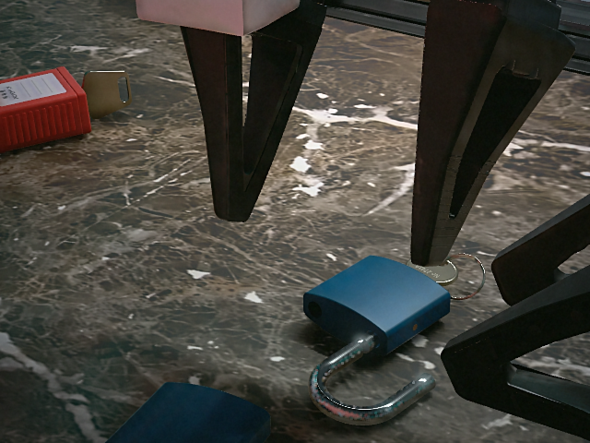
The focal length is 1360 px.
i need the depth for the red padlock located at (41,93) 608 mm.
Please tell me the depth of the blue padlock located at (356,310) as seen from the camera. 446 mm.
Is point (342,108) nearer than 400 mm to the camera or not? No.
Based on this photo, what's the distance between the red padlock located at (41,93) and point (172,251)? 131 mm.
I want the one farther from the camera, point (172,251) or point (69,77). Point (69,77).
Could you estimate how far point (548,208) is from the camera? 539 mm.
Point (378,6) is how far from the camera? 763 mm.
How far into the scene is point (379,216), counting from the camera? 538 mm.
